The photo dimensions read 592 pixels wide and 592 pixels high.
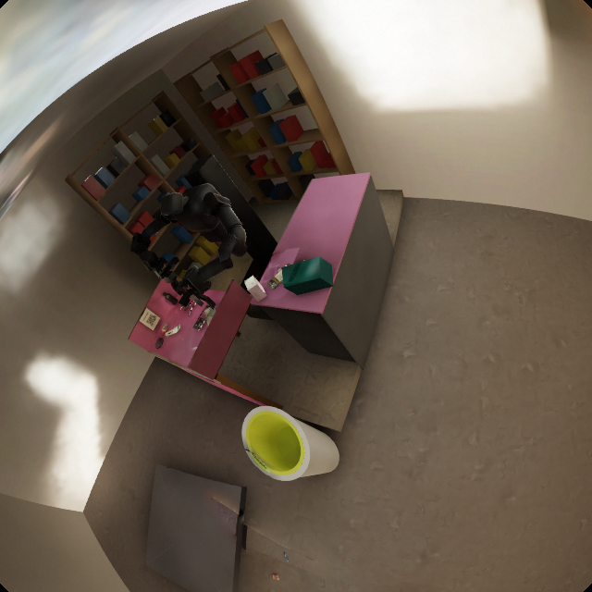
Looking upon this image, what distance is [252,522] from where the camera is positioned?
1574 mm

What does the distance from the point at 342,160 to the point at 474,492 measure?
2806 millimetres

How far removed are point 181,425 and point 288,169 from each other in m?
2.766

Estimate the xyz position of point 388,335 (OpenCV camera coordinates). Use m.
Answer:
(0.665, 0.284, 1.970)

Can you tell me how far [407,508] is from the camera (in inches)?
49.89

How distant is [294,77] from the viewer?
5.657 ft

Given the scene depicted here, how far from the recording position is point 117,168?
6.956ft

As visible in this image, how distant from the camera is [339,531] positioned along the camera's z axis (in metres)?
1.340

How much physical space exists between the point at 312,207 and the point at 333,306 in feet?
2.380

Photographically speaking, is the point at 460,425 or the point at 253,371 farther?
the point at 253,371

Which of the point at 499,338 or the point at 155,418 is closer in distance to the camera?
the point at 499,338

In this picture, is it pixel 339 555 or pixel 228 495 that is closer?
pixel 339 555

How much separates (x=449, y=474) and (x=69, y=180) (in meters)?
3.582

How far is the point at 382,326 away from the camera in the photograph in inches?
79.92

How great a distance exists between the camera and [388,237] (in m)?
2.164

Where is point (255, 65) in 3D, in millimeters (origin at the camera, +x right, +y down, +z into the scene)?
(-324, -1858, 1748)

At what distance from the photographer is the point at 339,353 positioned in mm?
1819
